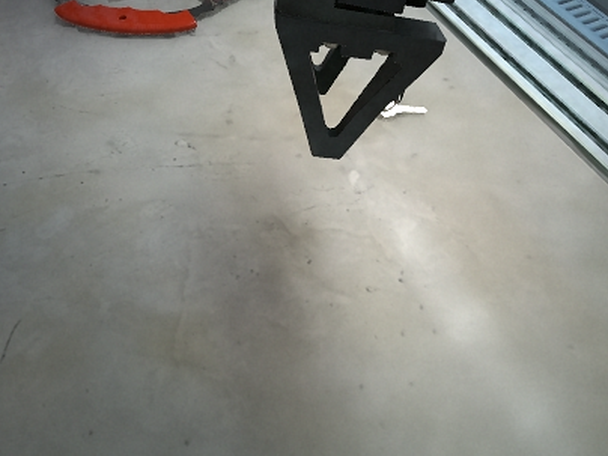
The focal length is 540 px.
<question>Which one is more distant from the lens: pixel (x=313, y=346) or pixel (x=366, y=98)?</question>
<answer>Pixel (x=313, y=346)</answer>
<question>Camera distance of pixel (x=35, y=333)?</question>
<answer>Roughly 11.7 in</answer>
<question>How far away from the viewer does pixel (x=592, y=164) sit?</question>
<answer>Roughly 14.3 in</answer>
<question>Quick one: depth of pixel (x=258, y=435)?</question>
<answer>Roughly 10.3 in</answer>
